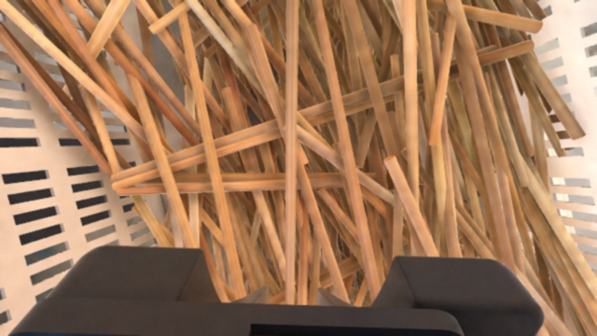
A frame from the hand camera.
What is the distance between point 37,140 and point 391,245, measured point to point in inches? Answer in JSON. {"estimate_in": 9.8}
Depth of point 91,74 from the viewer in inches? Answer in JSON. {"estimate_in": 7.1}
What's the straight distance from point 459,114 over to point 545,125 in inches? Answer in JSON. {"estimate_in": 2.1}
